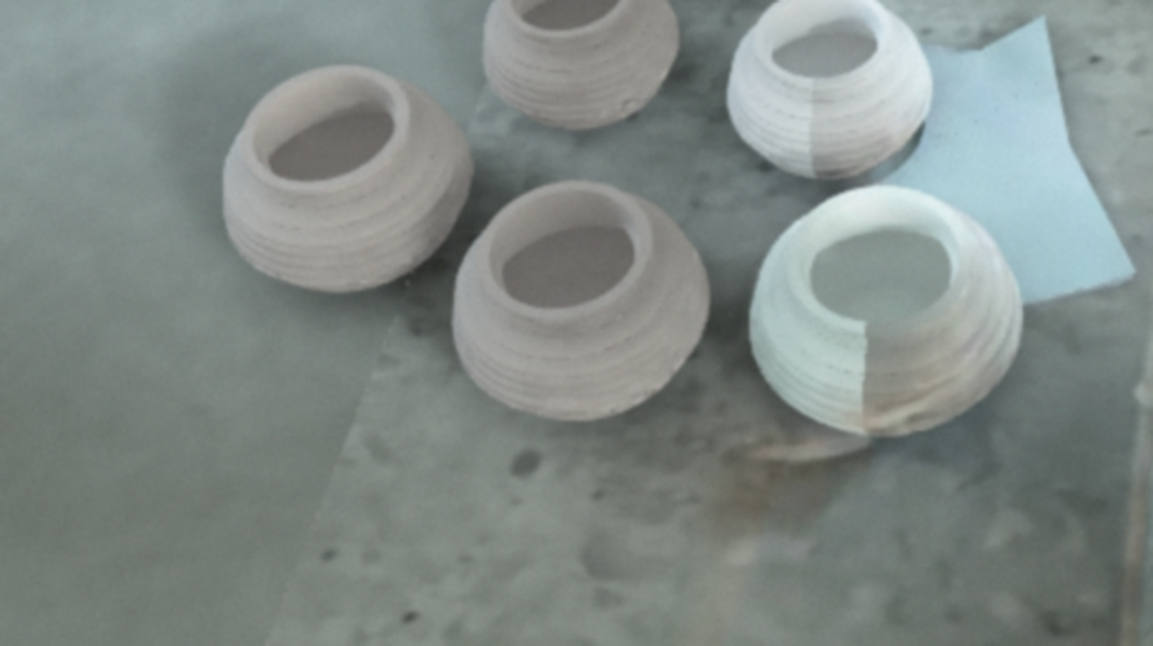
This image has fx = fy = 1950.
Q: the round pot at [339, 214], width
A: 109 mm
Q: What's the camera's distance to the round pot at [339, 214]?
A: 906 mm
